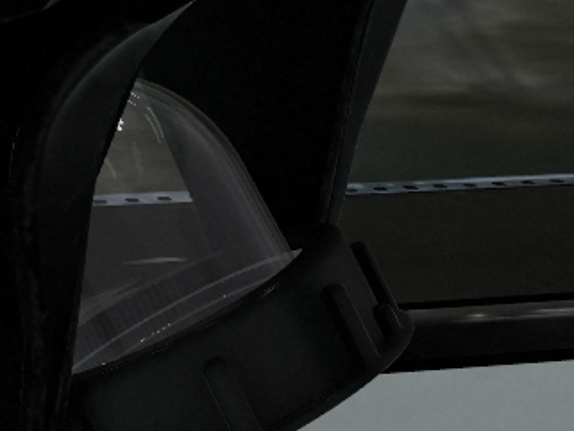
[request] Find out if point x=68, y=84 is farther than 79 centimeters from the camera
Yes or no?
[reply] no
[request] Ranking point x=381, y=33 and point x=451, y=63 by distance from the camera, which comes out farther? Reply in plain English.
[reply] It would be point x=451, y=63.
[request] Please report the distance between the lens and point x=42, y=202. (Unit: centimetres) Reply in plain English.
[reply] About 44.4 centimeters from the camera.
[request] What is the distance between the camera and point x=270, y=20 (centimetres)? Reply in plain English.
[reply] About 51.4 centimeters.
